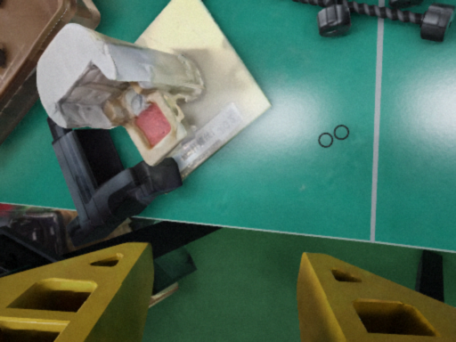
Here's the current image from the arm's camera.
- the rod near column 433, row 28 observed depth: 29.4 centimetres
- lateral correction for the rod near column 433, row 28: right: 13.8 centimetres
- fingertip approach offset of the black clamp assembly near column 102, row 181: 27.3 centimetres
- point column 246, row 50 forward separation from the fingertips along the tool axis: 31.5 centimetres
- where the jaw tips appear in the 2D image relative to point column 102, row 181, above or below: below
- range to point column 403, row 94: 32.8 centimetres
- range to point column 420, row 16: 30.3 centimetres
